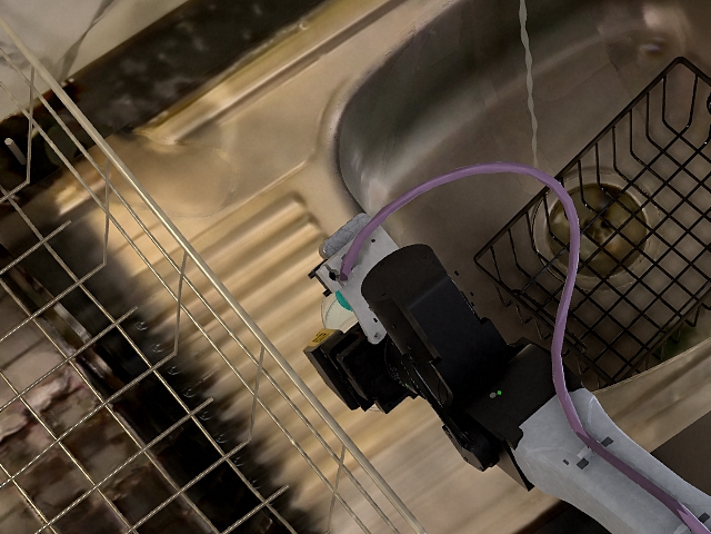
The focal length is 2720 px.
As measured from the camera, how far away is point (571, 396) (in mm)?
1765

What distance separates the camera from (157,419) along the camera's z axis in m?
2.131

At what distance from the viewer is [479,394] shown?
1797mm

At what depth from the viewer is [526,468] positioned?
1.771m

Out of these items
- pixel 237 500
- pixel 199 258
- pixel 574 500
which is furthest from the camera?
pixel 237 500

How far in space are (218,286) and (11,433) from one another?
294 mm

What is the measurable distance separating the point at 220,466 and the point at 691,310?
429 millimetres

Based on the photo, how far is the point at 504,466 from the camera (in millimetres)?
1808

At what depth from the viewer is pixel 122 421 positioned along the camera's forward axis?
84.30 inches

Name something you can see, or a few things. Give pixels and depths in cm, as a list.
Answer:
- dish rack (67, 403): 215.0 cm
- black wire basket (572, 162): 231.4 cm

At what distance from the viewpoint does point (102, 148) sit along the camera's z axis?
1.985m

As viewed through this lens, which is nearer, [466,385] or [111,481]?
[466,385]

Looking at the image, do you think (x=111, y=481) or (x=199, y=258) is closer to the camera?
(x=199, y=258)

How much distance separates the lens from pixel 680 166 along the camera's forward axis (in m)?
2.399

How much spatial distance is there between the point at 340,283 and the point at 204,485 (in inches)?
11.57

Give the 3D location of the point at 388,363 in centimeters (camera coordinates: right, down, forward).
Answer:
(2.3, 6.8, 192.5)

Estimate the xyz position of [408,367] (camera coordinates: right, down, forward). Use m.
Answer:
(0.035, 0.067, 1.821)

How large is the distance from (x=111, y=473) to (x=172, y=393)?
7.8cm
